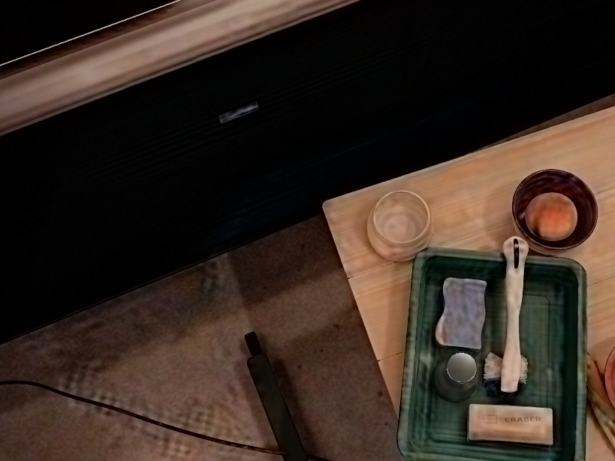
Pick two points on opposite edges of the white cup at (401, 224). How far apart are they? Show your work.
Physical size ≈ 11.9 cm
Edge pixels: (376, 250), (424, 202)
Size in pixels = √((424 - 376)² + (250 - 202)²) = 68 px
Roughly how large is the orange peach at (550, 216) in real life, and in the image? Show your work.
Physical size ≈ 8.5 cm
Edge pixels: (525, 216), (577, 216)
Size in pixels = 577 - 525 = 52 px
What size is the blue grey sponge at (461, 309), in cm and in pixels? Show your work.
Physical size ≈ 11.7 cm
Edge pixels: (457, 349), (465, 278)
Size in pixels = √((465 - 457)² + (349 - 278)²) = 71 px
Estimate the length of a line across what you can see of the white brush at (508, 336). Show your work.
Physical size ≈ 25.4 cm
Edge pixels: (502, 397), (520, 238)
Size in pixels = √((520 - 502)² + (397 - 238)²) = 160 px
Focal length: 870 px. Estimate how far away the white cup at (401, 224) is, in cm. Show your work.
Distance from the camera = focal length × physical size / size in pixels = 870 × 11.9 / 68 = 152.2 cm
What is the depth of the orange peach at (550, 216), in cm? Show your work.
Distance from the camera = focal length × physical size / size in pixels = 870 × 8.5 / 52 = 142.2 cm
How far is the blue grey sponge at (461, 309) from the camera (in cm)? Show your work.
Distance from the camera = focal length × physical size / size in pixels = 870 × 11.7 / 71 = 143.4 cm
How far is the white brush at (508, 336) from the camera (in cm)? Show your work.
Distance from the camera = focal length × physical size / size in pixels = 870 × 25.4 / 160 = 138.1 cm
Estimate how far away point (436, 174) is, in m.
1.524
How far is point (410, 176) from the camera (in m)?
1.521
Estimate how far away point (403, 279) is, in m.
1.455
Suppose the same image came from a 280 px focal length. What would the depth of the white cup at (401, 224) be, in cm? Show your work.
Distance from the camera = focal length × physical size / size in pixels = 280 × 11.9 / 68 = 49.0 cm
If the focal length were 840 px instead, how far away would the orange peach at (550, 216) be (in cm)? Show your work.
Distance from the camera = focal length × physical size / size in pixels = 840 × 8.5 / 52 = 137.3 cm
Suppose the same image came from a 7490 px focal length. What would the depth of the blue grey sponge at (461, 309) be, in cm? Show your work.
Distance from the camera = focal length × physical size / size in pixels = 7490 × 11.7 / 71 = 1234.3 cm
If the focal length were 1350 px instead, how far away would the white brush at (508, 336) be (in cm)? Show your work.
Distance from the camera = focal length × physical size / size in pixels = 1350 × 25.4 / 160 = 214.3 cm
